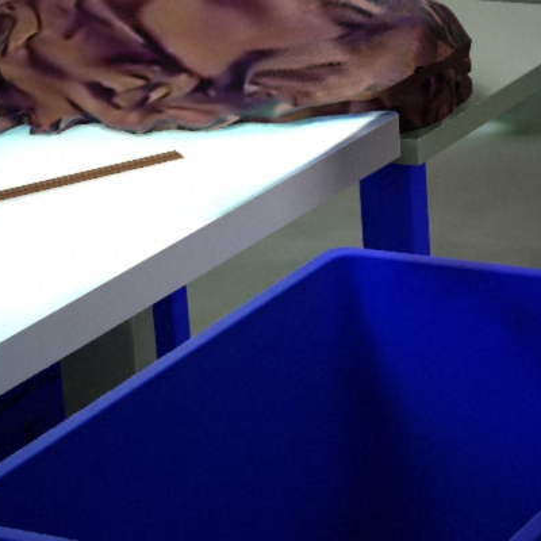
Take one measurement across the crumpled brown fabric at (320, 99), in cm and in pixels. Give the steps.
Actual span ≈ 33.3 cm
Endpoints: (98, 116), (452, 89)
Span in the image = √((452 − 98)² + (116 − 89)²) = 355 px
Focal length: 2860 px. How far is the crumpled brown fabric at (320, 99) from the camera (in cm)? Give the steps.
Distance = focal length × actual span ÷ span in the image = 2860 × 33.3 ÷ 355 = 268.3 cm
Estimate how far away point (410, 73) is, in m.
2.659
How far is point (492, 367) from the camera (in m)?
2.457
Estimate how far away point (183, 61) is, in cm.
269.0
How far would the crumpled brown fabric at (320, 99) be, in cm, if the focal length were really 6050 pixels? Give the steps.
Distance = focal length × actual span ÷ span in the image = 6050 × 33.3 ÷ 355 = 567.5 cm
